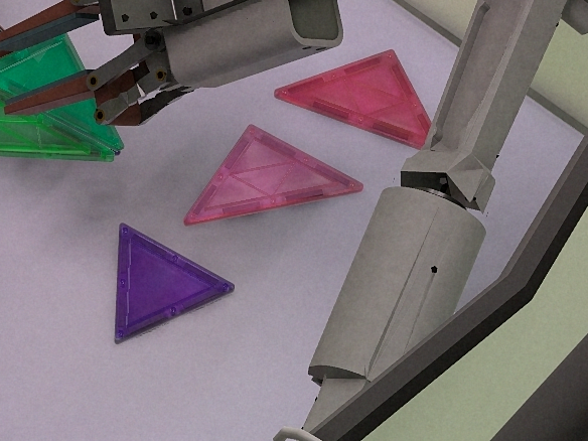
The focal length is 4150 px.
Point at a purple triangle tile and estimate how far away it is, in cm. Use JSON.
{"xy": [158, 269], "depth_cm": 222.5}
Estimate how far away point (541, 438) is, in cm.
97.0
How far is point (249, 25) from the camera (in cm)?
206.0
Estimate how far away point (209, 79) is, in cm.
209.0
